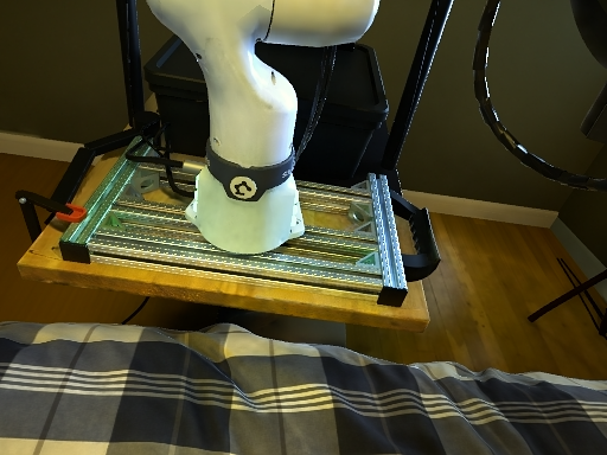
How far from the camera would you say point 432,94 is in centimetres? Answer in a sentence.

The range from the camera to point 432,94 is 178 centimetres.

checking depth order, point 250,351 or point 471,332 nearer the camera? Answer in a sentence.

Point 250,351 and point 471,332 differ in depth, and the closer of them is point 250,351.

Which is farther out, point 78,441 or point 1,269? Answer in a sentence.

Seen from the camera, of point 78,441 and point 1,269 the further one is point 1,269.

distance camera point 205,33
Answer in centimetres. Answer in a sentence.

Looking through the camera, point 205,33 is about 44 centimetres away.

